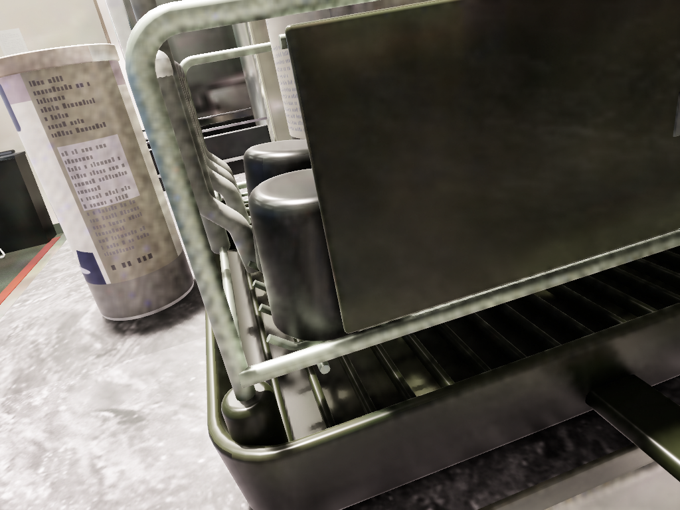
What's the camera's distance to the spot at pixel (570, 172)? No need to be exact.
6 inches
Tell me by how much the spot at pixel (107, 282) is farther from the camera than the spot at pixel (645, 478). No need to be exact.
5 inches
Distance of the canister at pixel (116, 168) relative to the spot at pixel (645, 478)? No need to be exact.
13 inches
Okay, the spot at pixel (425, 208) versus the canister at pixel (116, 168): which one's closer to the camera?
the spot at pixel (425, 208)
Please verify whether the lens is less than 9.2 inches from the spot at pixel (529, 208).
yes
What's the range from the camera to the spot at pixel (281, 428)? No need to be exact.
6 inches
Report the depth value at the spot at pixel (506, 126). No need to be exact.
5 inches
